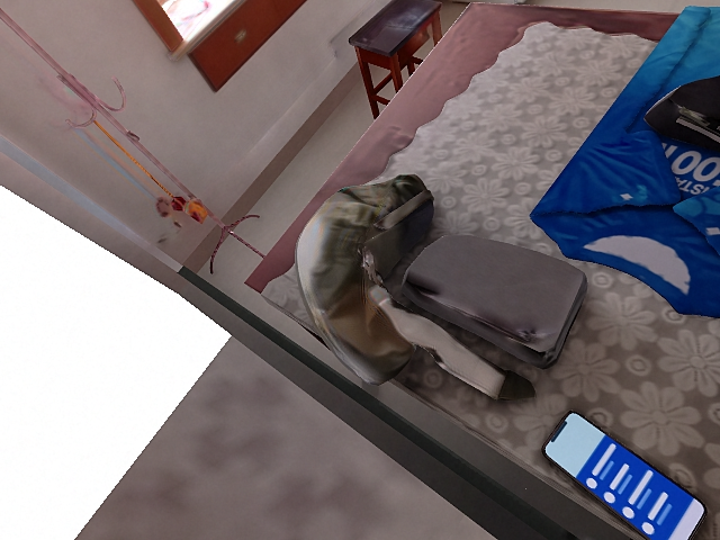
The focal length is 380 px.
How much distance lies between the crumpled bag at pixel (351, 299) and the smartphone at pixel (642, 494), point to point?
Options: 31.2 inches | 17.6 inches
17.6 inches
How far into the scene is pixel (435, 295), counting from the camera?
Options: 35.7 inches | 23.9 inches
23.9 inches
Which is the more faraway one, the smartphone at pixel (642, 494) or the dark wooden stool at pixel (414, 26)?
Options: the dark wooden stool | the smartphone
the dark wooden stool
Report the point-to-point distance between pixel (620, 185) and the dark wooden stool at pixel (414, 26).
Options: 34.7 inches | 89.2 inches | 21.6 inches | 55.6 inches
55.6 inches
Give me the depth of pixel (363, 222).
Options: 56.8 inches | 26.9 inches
26.9 inches
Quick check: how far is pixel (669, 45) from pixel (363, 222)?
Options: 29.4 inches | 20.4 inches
29.4 inches
